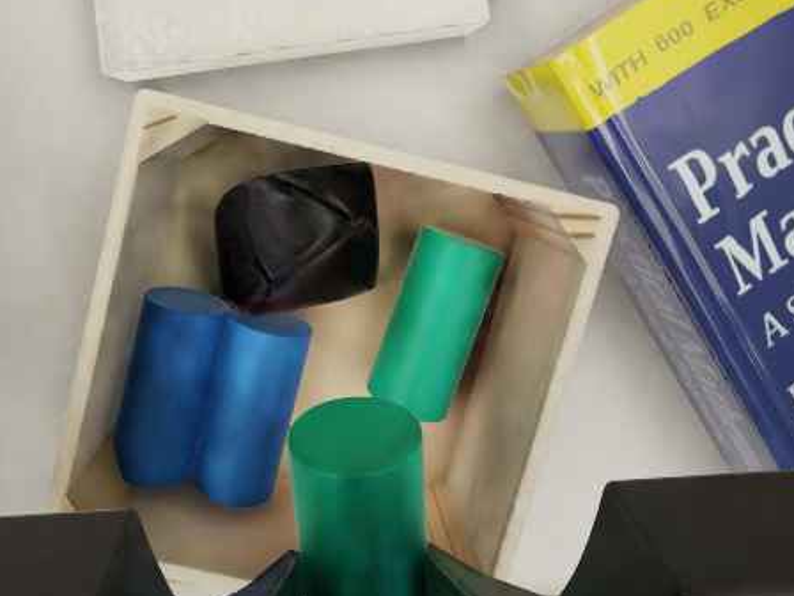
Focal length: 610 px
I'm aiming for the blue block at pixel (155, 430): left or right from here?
Left

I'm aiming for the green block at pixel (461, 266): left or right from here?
Right

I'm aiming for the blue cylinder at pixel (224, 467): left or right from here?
Left

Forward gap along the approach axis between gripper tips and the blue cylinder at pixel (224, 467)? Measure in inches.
About 2.0 in

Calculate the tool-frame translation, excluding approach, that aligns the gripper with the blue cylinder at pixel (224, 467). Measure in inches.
Left 1.6 in; down 0.8 in

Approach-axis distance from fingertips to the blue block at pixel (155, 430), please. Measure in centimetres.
About 5.3 cm

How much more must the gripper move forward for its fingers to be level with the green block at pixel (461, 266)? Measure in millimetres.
About 68 mm

